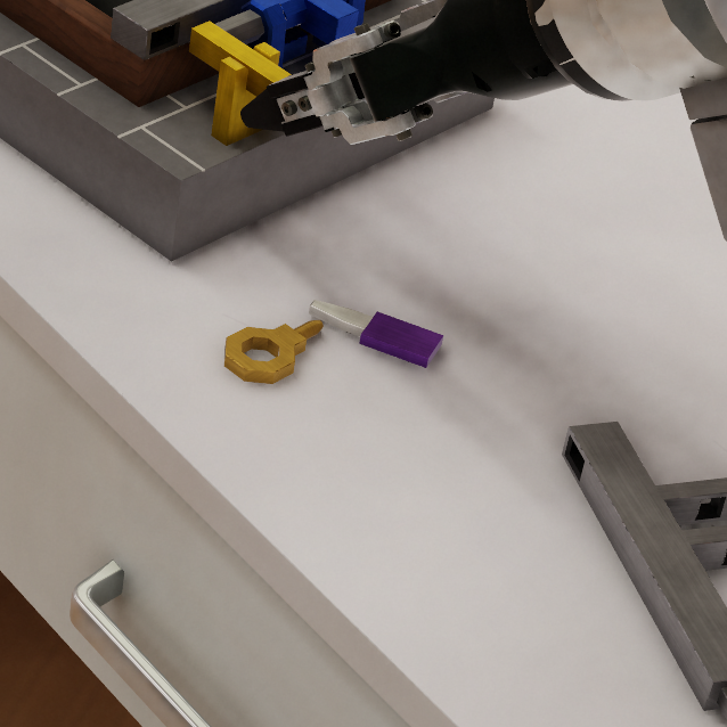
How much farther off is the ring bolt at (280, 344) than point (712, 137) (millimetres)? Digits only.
150
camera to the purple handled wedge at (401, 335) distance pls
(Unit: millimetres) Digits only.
1030
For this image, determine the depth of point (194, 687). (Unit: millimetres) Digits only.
1016
